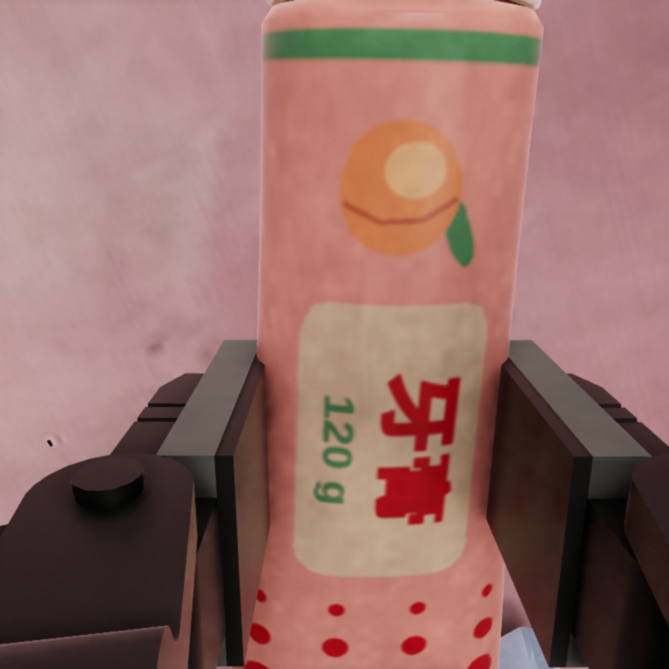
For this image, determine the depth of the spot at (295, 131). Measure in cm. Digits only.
6.2

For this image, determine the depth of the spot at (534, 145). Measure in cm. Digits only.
21.5

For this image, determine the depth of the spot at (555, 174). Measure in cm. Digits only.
21.8

